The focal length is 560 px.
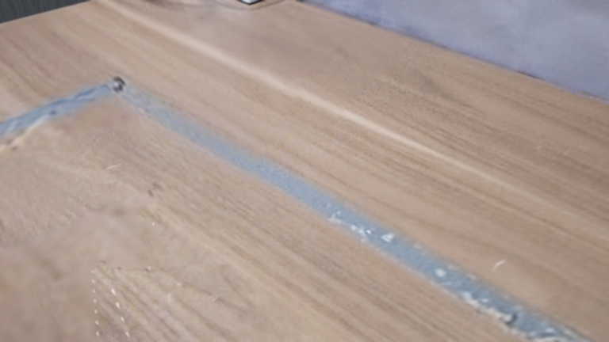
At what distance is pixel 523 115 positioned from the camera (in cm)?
44.4

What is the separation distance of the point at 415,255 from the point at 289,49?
0.29 meters

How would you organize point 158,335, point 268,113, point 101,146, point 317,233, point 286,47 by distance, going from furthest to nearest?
point 286,47
point 268,113
point 101,146
point 317,233
point 158,335

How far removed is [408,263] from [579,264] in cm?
9.5

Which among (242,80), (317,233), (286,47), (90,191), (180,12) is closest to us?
(317,233)

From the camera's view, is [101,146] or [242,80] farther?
[242,80]

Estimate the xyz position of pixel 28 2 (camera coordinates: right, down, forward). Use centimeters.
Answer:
(-86.6, -52.8, 174.7)

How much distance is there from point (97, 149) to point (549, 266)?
30.3 centimetres

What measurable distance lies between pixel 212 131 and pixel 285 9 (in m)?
0.27

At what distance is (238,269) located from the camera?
0.30m

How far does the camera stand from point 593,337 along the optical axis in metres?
0.27

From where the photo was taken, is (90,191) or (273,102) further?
(273,102)

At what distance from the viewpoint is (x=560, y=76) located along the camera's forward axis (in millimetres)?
485

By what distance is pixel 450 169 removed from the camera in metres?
0.38

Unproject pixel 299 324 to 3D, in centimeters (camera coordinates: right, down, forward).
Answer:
(-0.3, 7.6, 27.3)

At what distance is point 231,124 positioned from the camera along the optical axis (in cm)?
42.6

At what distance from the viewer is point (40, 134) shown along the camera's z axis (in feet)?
1.34

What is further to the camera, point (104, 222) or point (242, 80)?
point (242, 80)

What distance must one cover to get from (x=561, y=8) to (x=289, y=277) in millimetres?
331

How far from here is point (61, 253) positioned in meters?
0.31

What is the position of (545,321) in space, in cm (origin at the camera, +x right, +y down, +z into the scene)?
(12.0, 7.5, 27.8)

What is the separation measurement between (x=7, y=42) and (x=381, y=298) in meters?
0.46

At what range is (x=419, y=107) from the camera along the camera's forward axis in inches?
17.80
